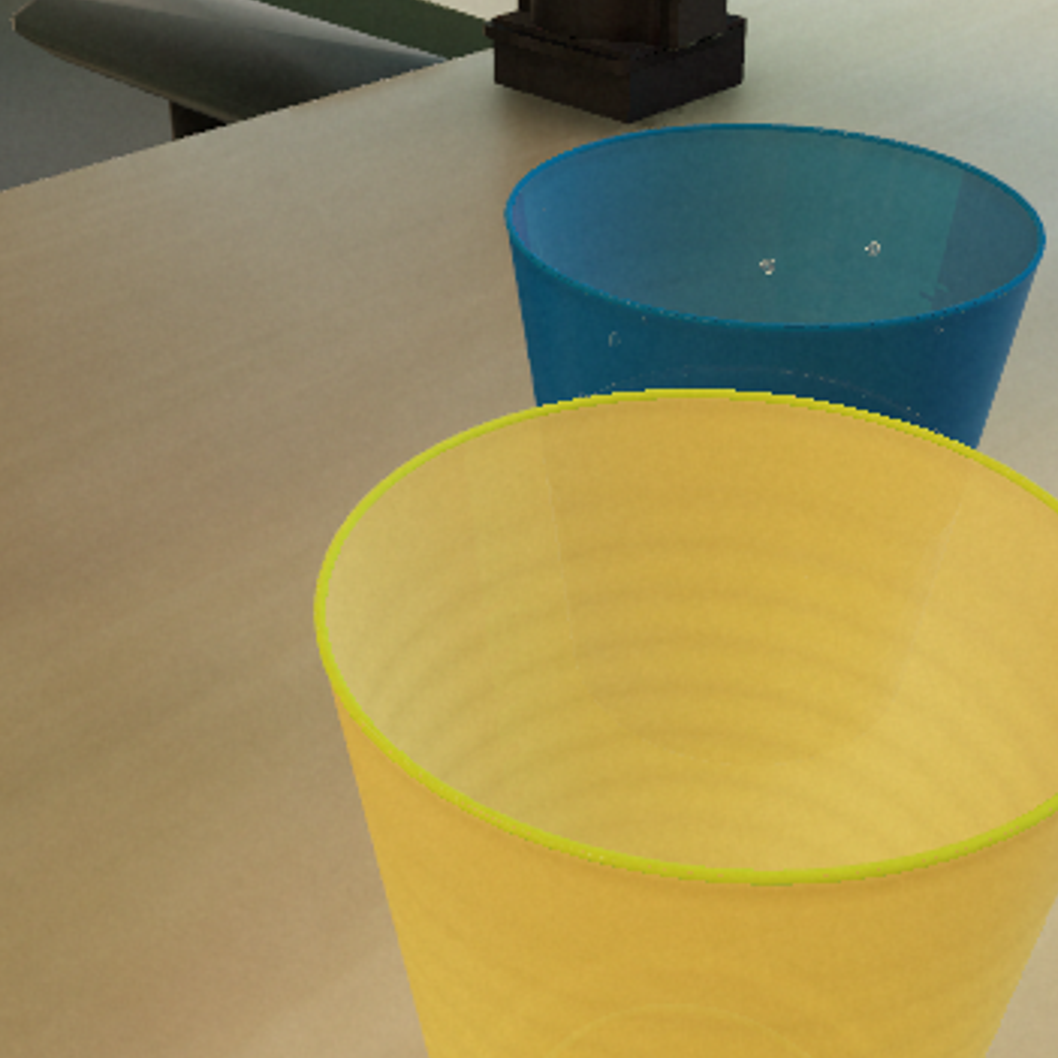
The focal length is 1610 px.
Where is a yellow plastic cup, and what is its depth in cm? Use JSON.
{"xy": [697, 1047], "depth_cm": 13.3}
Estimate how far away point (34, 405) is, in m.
0.353
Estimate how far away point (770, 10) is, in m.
0.634
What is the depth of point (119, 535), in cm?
30.9
